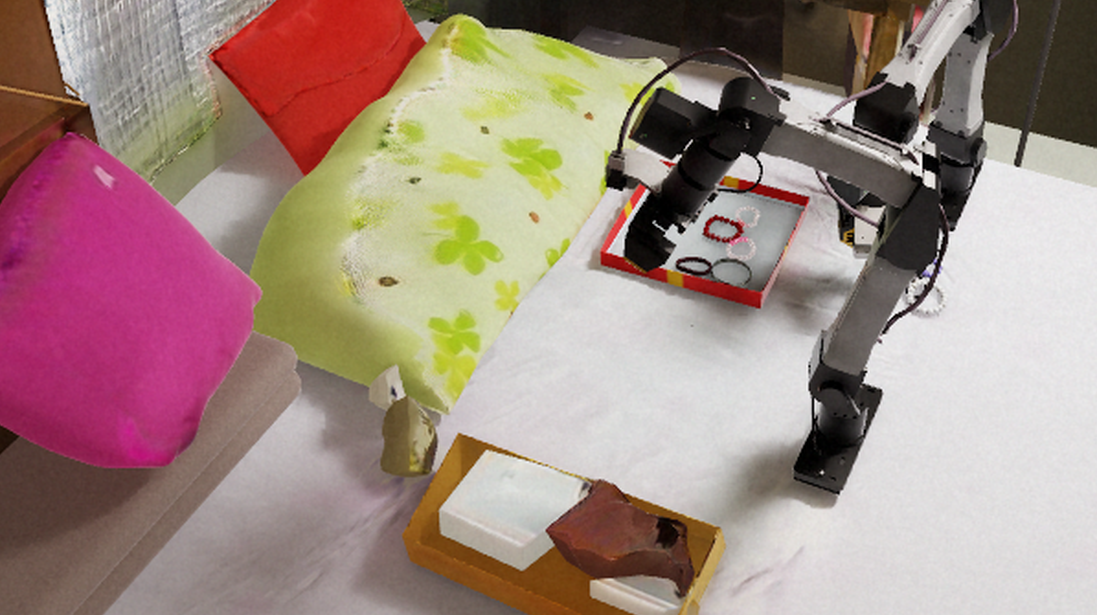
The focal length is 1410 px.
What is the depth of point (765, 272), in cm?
220.4
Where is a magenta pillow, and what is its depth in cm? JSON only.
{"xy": [113, 329], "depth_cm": 166.7}
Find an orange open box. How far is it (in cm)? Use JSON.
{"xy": [568, 588], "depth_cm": 174.6}
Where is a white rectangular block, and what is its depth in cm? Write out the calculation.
Position in the image: (500, 500)
Edge pixels: (489, 556), (531, 462)
Apparent size = √((531 - 489)² + (556 - 462)²) = 103 px
Actual size ≈ 13.4 cm
Depth = focal length × actual size / apparent size = 1410 × 13.4 / 103 = 183.4 cm
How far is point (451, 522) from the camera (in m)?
1.788
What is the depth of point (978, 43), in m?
2.100
